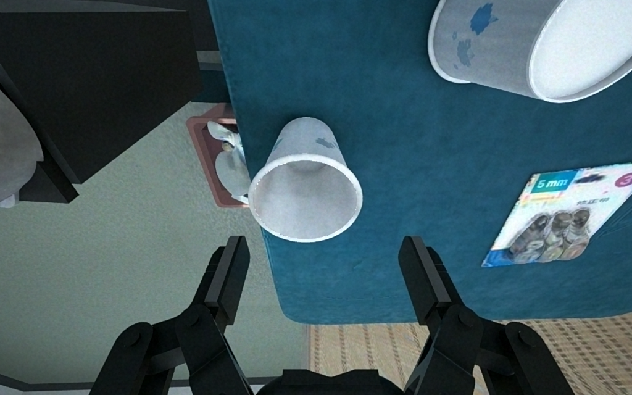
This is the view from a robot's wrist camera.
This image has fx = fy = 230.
jaw tips to the white paper cup at pixel (315, 176) forward along the gripper's axis: 3.8 inches
forward distance from fingertips along the gripper's axis to point (376, 168): 4.4 inches
point (268, 24) depth along approach from the gripper tips: 4.3 inches
the white paper cup at pixel (315, 176) L-R distance from jaws: 0.2 inches left
point (268, 24) sideways distance from gripper: 1.5 inches left
point (550, 132) horizontal side vs hand: right
